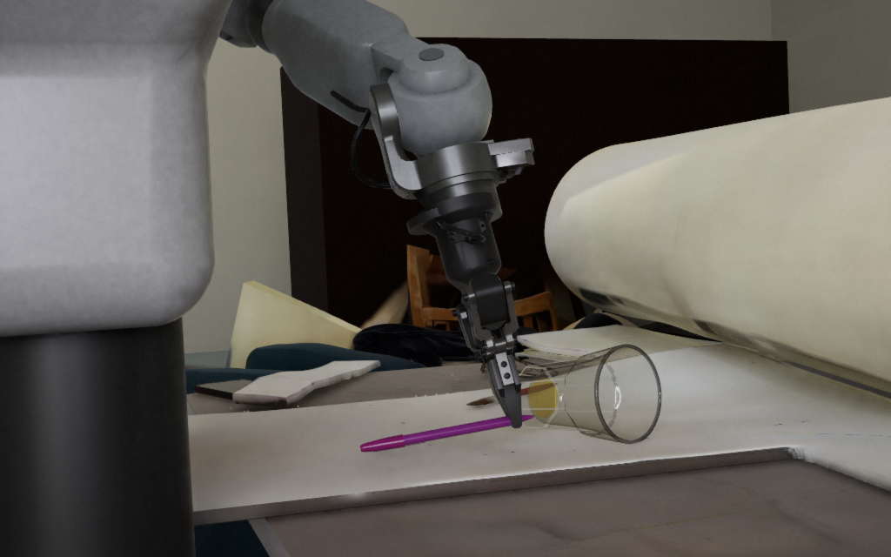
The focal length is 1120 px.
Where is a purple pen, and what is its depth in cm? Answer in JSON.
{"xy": [442, 433], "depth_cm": 92.6}
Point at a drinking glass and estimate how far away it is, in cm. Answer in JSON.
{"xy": [576, 392], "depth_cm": 98.3}
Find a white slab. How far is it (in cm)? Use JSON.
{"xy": [292, 387], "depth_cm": 138.4}
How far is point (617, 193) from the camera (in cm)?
163.2
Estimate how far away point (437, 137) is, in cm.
95.8
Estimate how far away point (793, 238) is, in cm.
112.4
